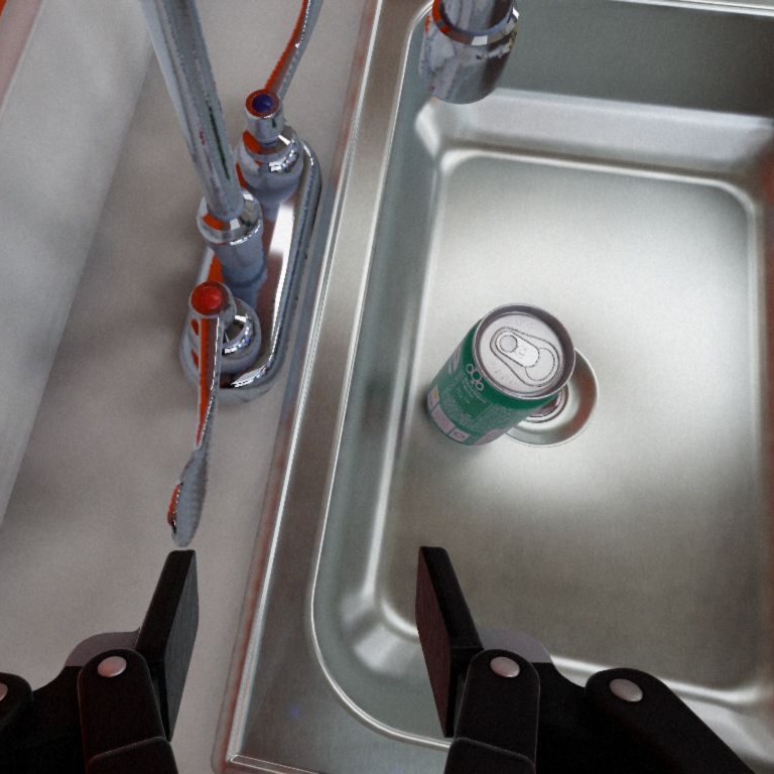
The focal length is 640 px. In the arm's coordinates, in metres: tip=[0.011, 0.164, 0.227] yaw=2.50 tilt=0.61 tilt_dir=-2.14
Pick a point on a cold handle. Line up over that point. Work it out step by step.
Cold handle: at (262, 139)
Going straight down, the gripper lands at: (320, 579)
Gap right in the image: about -0.025 m
Gap up in the image: about 0.207 m
Image right, in the arm's axes = (cos(yaw), sin(yaw)) = (cos(2.50), sin(2.50)) = (-0.801, 0.598)
Image up, in the arm's axes = (-sin(yaw), cos(yaw)) = (-0.598, -0.801)
Move = gap right * image right + gap up * image up = -0.025 * (-0.801, 0.598) + 0.207 * (-0.598, -0.801) = (-0.104, -0.181) m
Target = tip + move = (0.011, 0.164) + (-0.104, -0.181) = (-0.093, -0.017) m
Distance to move = sqrt((-0.104)^2 + (-0.181)^2) = 0.209 m
Lined up already (within 0.02 m)? 0.209 >= 0.02, so no
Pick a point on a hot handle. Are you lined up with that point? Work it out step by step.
Hot handle: at (218, 328)
Going straight down, the gripper lands at: (320, 579)
Gap right in the image: about -0.040 m
Gap up in the image: about 0.101 m
Image right, in the arm's axes = (cos(yaw), sin(yaw)) = (cos(2.50), sin(2.50)) = (-0.801, 0.598)
Image up, in the arm's axes = (-sin(yaw), cos(yaw)) = (-0.598, -0.801)
Move = gap right * image right + gap up * image up = -0.040 * (-0.801, 0.598) + 0.101 * (-0.598, -0.801) = (-0.028, -0.105) m
Target = tip + move = (0.011, 0.164) + (-0.028, -0.105) = (-0.017, 0.059) m
Distance to move = sqrt((-0.028)^2 + (-0.105)^2) = 0.109 m
Lined up (within 0.02 m)? 0.109 >= 0.02, so no
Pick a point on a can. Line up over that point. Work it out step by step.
Can: at (519, 373)
Going straight down, the gripper lands at: (320, 579)
Gap right in the image: about 0.104 m
Gap up in the image: about 0.103 m
Image right, in the arm's axes = (cos(yaw), sin(yaw)) = (cos(2.50), sin(2.50)) = (-0.801, 0.598)
Image up, in the arm's axes = (-sin(yaw), cos(yaw)) = (-0.598, -0.801)
Move = gap right * image right + gap up * image up = 0.104 * (-0.801, 0.598) + 0.103 * (-0.598, -0.801) = (-0.145, -0.020) m
Target = tip + move = (0.011, 0.164) + (-0.145, -0.020) = (-0.134, 0.144) m
Distance to move = sqrt((-0.145)^2 + (-0.020)^2) = 0.146 m
Lined up already (within 0.02 m)? 0.146 >= 0.02, so no
